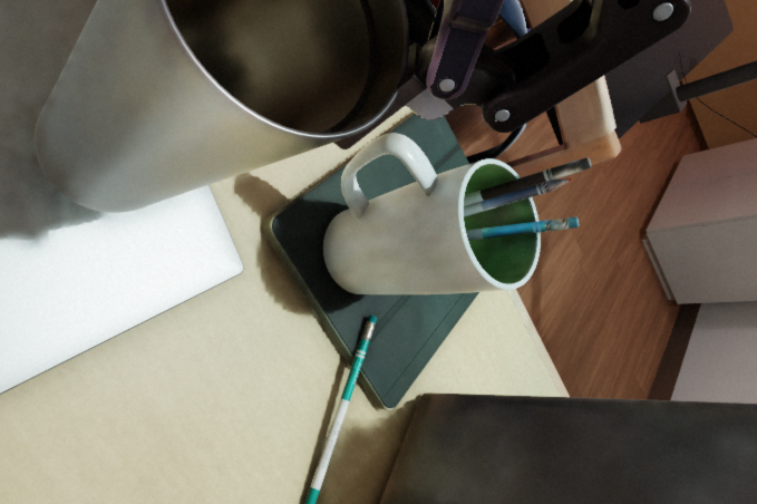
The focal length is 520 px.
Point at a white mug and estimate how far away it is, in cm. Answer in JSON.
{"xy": [376, 252], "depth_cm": 36.1}
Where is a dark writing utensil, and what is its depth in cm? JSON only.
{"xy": [513, 184], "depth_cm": 34.6}
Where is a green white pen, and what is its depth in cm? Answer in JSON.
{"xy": [333, 434], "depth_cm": 39.0}
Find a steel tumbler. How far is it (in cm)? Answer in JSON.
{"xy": [213, 68], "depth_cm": 23.9}
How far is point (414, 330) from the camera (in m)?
0.466
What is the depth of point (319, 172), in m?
0.448
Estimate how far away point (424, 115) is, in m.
0.164
